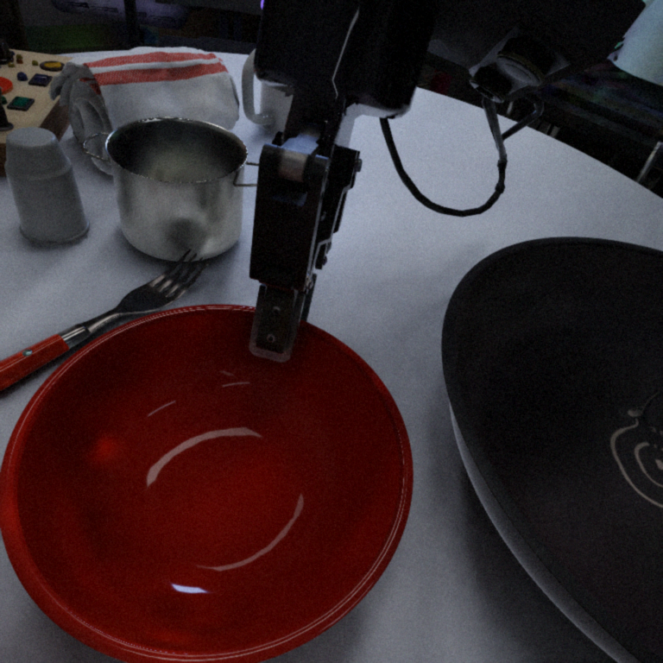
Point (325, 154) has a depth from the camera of 200 mm.
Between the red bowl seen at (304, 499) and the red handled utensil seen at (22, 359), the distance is 171 mm.
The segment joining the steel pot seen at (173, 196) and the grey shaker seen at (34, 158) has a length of 88 mm.
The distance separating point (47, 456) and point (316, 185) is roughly 154 mm.
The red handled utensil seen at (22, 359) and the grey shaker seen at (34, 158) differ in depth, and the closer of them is the red handled utensil.
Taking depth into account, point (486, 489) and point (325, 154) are 164 mm apart.
